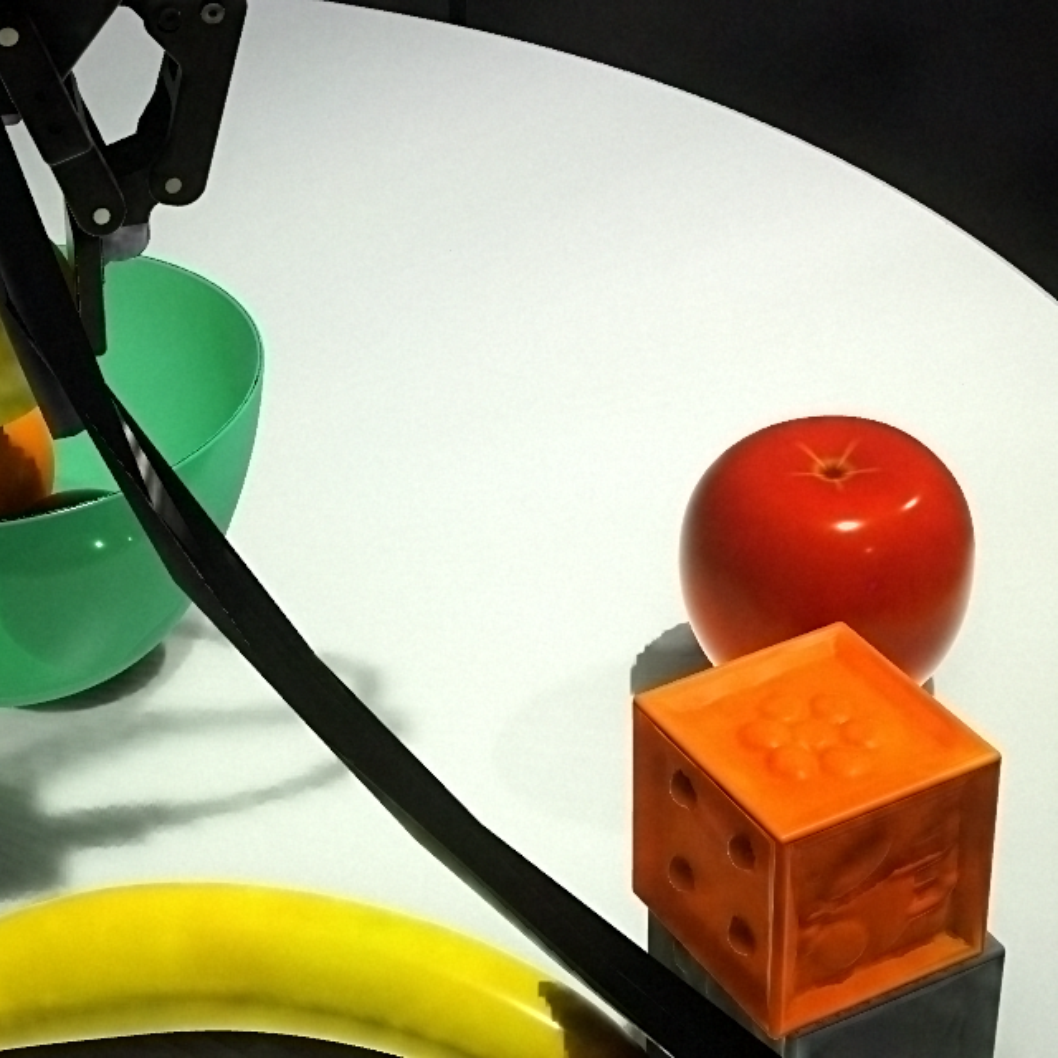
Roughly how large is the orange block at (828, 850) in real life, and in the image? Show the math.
Real size ≈ 7.5 cm
Opposite edges: (747, 654), (887, 993)
Size in the image = √((887 − 747)² + (993 − 654)²) = 367 px
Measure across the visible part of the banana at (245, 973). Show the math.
Real size ≈ 3.3 cm
Opposite edges: (245, 884), (245, 1031)
Size in the image = 1031 − 884 = 147 px
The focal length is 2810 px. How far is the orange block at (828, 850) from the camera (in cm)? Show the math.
Depth = focal length × real size ÷ size in the image = 2810 × 7.5 ÷ 367 = 57.4 cm
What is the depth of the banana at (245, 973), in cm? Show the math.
Depth = focal length × real size ÷ size in the image = 2810 × 3.3 ÷ 147 = 63.1 cm
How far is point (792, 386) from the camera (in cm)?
88.6
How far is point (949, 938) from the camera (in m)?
0.580
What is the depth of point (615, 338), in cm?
92.0
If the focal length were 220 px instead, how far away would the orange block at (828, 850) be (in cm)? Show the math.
Depth = focal length × real size ÷ size in the image = 220 × 7.5 ÷ 367 = 4.5 cm
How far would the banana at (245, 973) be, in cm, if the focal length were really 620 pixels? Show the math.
Depth = focal length × real size ÷ size in the image = 620 × 3.3 ÷ 147 = 13.9 cm
